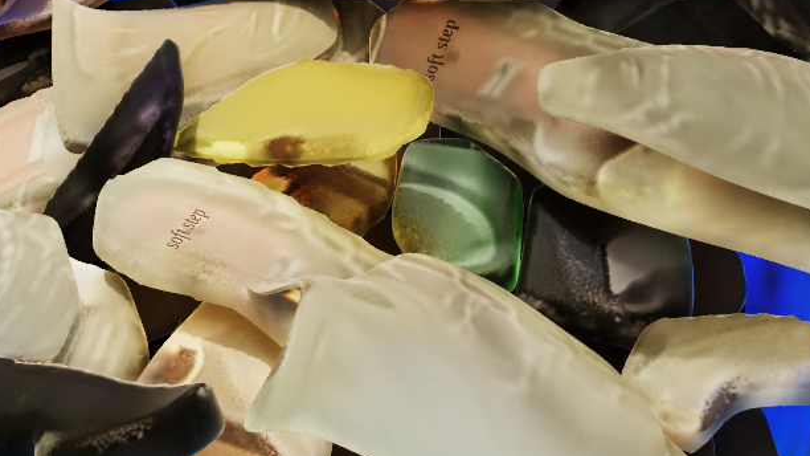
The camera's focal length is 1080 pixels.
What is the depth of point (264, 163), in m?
0.44
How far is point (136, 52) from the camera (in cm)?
48.7
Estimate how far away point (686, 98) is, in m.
0.37
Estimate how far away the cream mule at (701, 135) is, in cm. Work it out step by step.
True size ~ 7.0 cm
Endpoints: (672, 233), (728, 47)
Apparent size = sqrt((728 - 672)**2 + (233 - 47)**2) = 194 px
Distance from the camera = focal length * true size / apparent size = 1080 * 7.0 / 194 = 39.0 cm
